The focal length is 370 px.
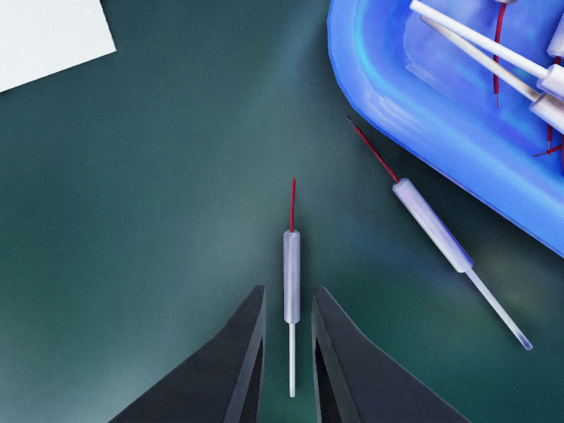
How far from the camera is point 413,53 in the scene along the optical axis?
10.6 cm

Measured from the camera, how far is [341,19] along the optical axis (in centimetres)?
8.5

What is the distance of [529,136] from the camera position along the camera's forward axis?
0.106 meters

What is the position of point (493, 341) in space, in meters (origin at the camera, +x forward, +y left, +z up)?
(0.130, -0.074, -0.046)

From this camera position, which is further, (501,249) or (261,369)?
(501,249)

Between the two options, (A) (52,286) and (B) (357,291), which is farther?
(A) (52,286)

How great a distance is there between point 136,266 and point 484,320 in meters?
0.135

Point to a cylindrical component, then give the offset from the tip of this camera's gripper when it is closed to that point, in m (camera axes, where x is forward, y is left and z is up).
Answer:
(290, 236), offset (0.016, -0.001, 0.019)

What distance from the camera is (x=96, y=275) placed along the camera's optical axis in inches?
6.37

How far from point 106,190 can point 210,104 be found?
0.057 m

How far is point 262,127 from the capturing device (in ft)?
0.413

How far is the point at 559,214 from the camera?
0.088 m

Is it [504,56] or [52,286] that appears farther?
[52,286]

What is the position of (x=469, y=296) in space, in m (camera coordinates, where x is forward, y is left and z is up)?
(0.127, -0.065, -0.029)

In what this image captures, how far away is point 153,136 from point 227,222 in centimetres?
4.1

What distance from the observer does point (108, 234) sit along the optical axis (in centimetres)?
15.4

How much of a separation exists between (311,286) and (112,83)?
10.4 cm

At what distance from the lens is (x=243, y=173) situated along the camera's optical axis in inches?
5.21
